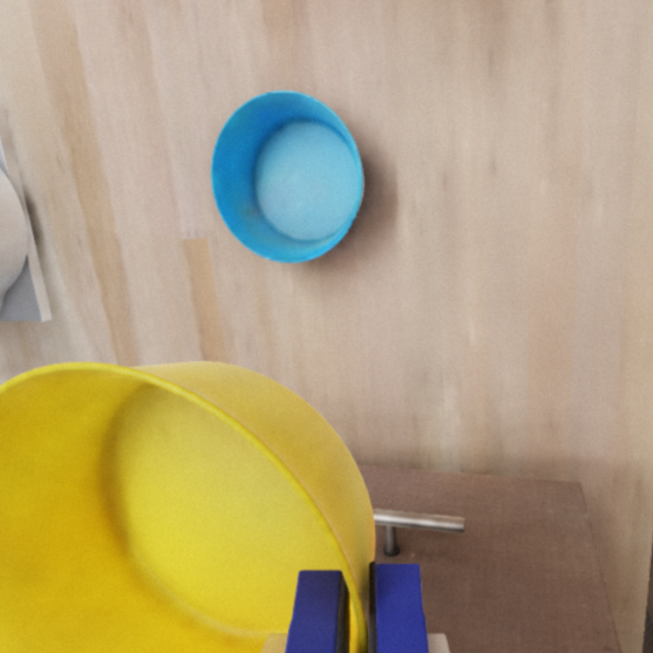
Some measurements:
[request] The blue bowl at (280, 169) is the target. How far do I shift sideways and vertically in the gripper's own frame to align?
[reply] Left: 6.9 cm; up: 13.0 cm
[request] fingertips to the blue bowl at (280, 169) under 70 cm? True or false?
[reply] True
